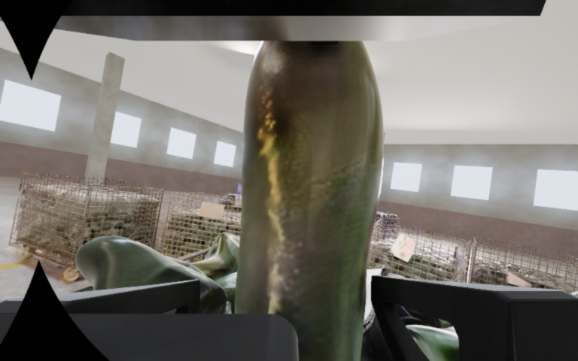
Estimate how far from the lens the spot at column 242, row 212 is. Answer in a sentence.
Seen from the camera, the spot at column 242, row 212 lies at a depth of 14.2 centimeters.
Estimate how far from the lens the spot at column 217, row 254 is. Answer in a sentence.
Seen from the camera, the spot at column 217, row 254 lies at a depth of 63.3 centimeters.
Estimate how far from the lens the spot at column 317, row 86 is. Answer in a sentence.
Seen from the camera, the spot at column 317, row 86 lies at a depth of 12.3 centimeters.
Estimate how far from the lens the spot at column 264, row 56 is. Answer in a sentence.
Seen from the camera, the spot at column 264, row 56 lies at a depth of 13.5 centimeters.
Estimate how far from the lens the spot at column 158, row 8 is. Answer in a sentence.
Seen from the camera, the spot at column 158, row 8 lies at a depth of 1.7 centimeters.
Estimate how far from the lens the spot at column 356, row 286 is. Answer in a sentence.
Seen from the camera, the spot at column 356, row 286 lies at a depth of 9.9 centimeters.
In this picture, how far from the camera is the spot at column 258, row 252? Answer in a sentence.
The spot at column 258, row 252 sits 10.7 centimeters from the camera.
Please give distance of the spot at column 264, row 56 from the spot at column 217, row 254. Answer in a sentence.
The Euclidean distance from the spot at column 264, row 56 to the spot at column 217, row 254 measures 59.2 centimeters.
